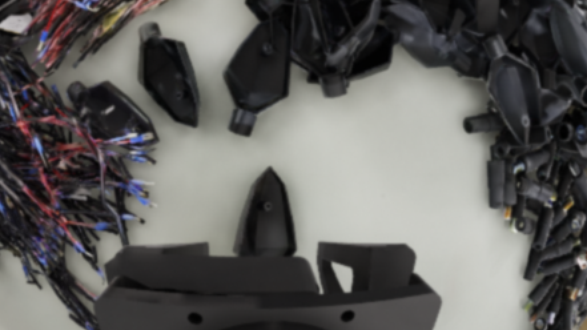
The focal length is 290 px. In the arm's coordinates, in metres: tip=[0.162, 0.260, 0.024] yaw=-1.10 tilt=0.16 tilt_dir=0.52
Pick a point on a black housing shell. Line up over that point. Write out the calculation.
Black housing shell: at (273, 234)
Where the gripper would land: (262, 238)
Error right in the picture ≈ 0.008 m
Error up in the picture ≈ 0.003 m
Picture right, in the arm's axes = (cos(yaw), sin(yaw)) = (cos(-1.10), sin(-1.10)) = (0.454, -0.891)
Picture up, in the arm's axes = (-sin(yaw), cos(yaw)) = (0.891, 0.454)
Move = error right × picture right + error up × picture up = 0.008 × (0.454, -0.891) + 0.003 × (0.891, 0.454) = (0.006, -0.006) m
Goal = tip + move = (0.162, 0.260) + (0.006, -0.006) = (0.168, 0.254) m
Length of the move = √(0.006² + (-0.006)²) = 0.008 m
Lined up before moving (within 0.02 m)? 0.008 < 0.02, so yes
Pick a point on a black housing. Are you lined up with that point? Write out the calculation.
Black housing: at (242, 79)
Where the gripper would land: (262, 238)
Error right in the picture ≈ -0.014 m
Error up in the picture ≈ 0.116 m
Picture right, in the arm's axes = (cos(yaw), sin(yaw)) = (cos(-1.10), sin(-1.10)) = (0.454, -0.891)
Picture up, in the arm's axes = (-sin(yaw), cos(yaw)) = (0.891, 0.454)
Move = error right × picture right + error up × picture up = -0.014 × (0.454, -0.891) + 0.116 × (0.891, 0.454) = (0.097, 0.065) m
Goal = tip + move = (0.162, 0.260) + (0.097, 0.065) = (0.259, 0.325) m
Length of the move = √(0.097² + 0.065²) = 0.117 m
Lined up (within 0.02 m)? 0.117 ≥ 0.02, so no
